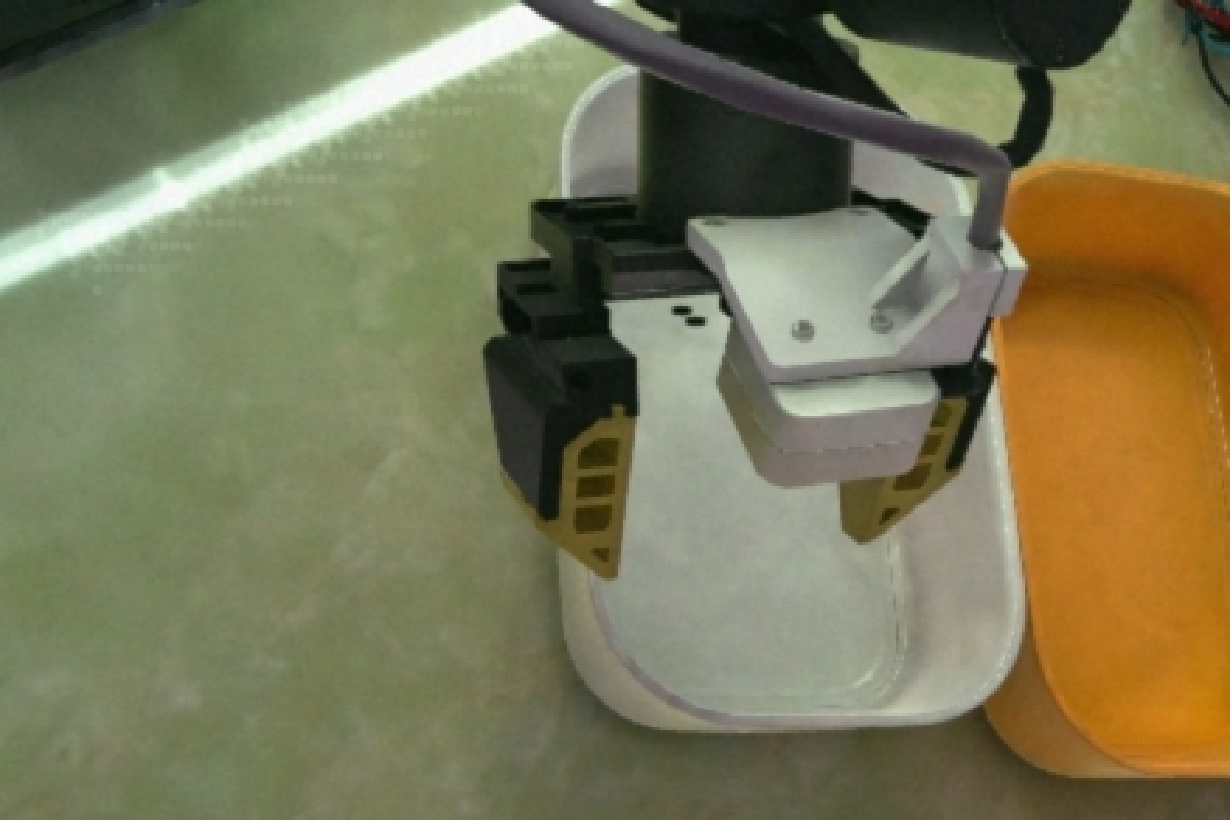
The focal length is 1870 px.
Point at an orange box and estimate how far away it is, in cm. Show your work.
Pixel: (1228, 405)
Edges: (1187, 777), (1200, 177)
Size in pixels = √((1200 - 1187)² + (777 - 177)²) = 600 px
Actual size ≈ 24.5 cm
Distance = focal length · actual size / size in pixels = 1870 · 24.5 / 600 = 76.4 cm
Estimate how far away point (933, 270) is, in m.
0.43
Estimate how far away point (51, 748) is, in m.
0.59
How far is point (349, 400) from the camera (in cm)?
66.0
